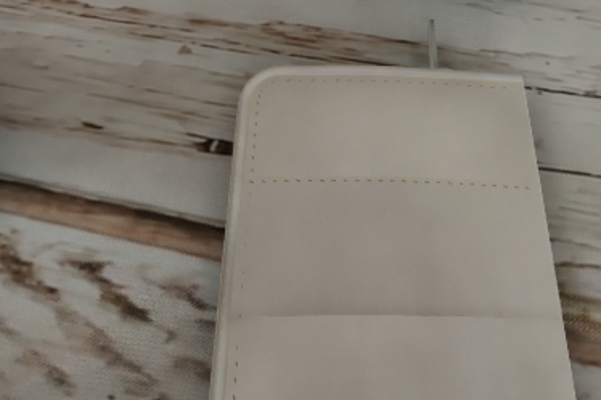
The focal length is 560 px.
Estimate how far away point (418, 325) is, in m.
0.136
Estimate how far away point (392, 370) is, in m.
0.131
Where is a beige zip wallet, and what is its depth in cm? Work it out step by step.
Location: (405, 171)
Edge pixels: (223, 250), (551, 250)
Size in the image = 551 − 223 = 328 px
True size ≈ 8.7 cm
Depth = focal length × true size ÷ size in the image = 560 × 8.7 ÷ 328 = 14.9 cm
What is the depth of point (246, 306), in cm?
13.8
